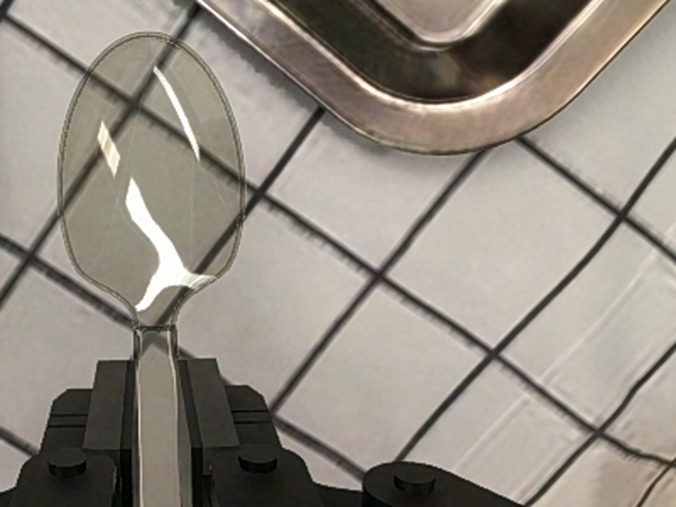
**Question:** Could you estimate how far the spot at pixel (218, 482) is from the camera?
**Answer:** Maybe 11 cm.

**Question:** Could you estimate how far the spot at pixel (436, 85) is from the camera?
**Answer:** Maybe 22 cm.

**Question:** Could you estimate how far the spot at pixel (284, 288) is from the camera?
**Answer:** Maybe 24 cm.

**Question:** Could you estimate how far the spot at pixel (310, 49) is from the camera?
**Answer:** Maybe 20 cm.

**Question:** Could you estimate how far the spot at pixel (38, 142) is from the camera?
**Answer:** Maybe 22 cm.

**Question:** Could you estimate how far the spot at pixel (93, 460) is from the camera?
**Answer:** Maybe 12 cm.

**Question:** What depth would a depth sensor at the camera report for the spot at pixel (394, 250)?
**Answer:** 24 cm or so.

